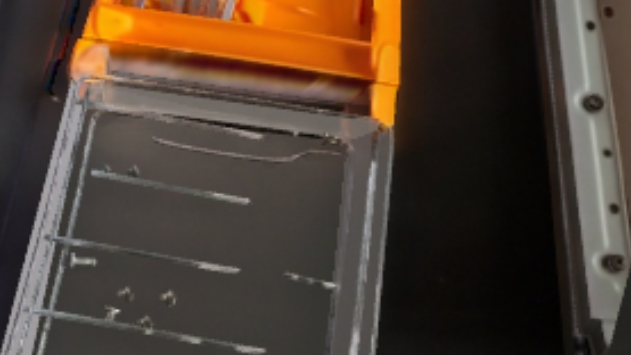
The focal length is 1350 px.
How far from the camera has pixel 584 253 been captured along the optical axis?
359 millimetres

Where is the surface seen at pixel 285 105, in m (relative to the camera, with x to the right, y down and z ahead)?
(-0.008, -0.020, 0.382)

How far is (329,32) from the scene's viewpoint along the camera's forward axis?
16.15 inches

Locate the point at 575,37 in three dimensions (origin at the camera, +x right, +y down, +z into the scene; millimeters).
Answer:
(75, -41, 403)

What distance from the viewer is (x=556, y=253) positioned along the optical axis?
0.378 m

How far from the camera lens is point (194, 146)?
1.259ft

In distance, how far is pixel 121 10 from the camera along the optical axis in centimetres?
39.4

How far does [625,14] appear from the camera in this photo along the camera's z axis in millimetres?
420

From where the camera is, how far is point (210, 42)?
1.284 ft

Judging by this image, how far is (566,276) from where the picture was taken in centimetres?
36.6

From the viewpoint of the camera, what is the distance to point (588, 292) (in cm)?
35.3
